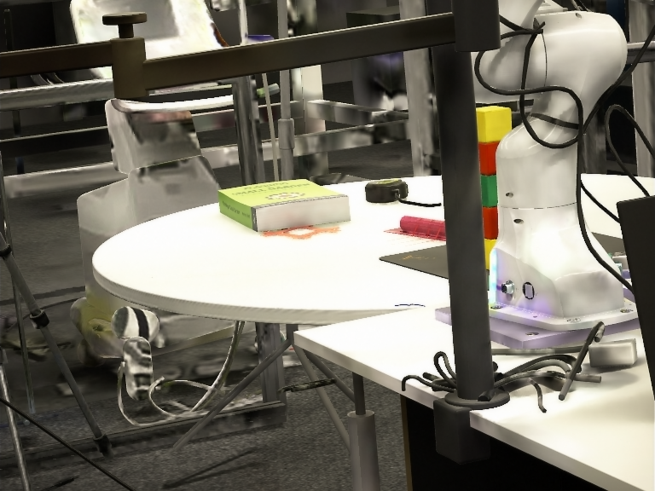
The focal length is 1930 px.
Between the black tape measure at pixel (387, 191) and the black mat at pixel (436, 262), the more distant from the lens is the black tape measure.
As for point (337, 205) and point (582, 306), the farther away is point (337, 205).
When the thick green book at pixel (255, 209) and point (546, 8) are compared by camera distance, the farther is the thick green book at pixel (255, 209).
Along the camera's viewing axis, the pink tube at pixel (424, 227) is 3.31 meters out.
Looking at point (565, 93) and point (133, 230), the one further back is point (133, 230).
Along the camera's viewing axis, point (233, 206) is 3.59 meters out.
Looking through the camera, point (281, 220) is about 3.47 meters away.
